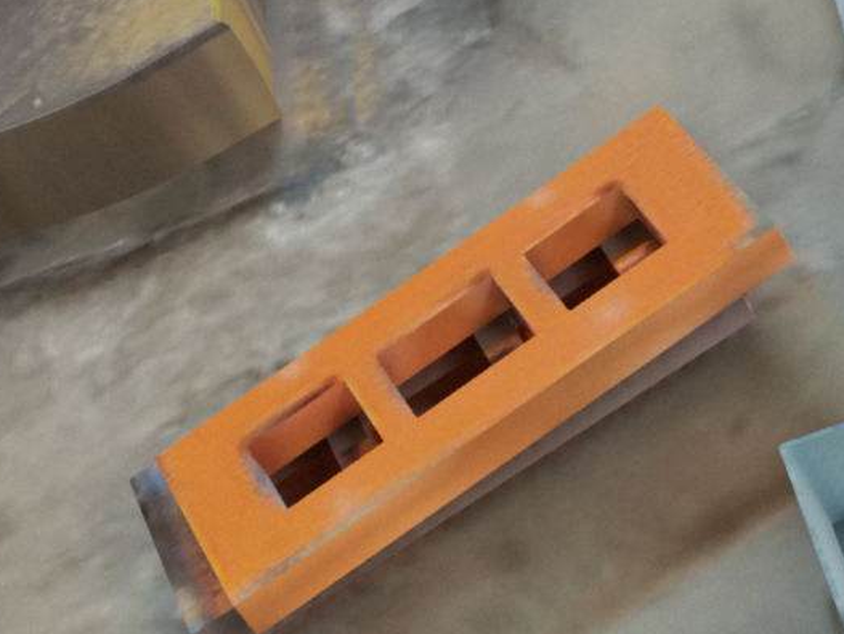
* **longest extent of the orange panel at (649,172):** 18 centimeters
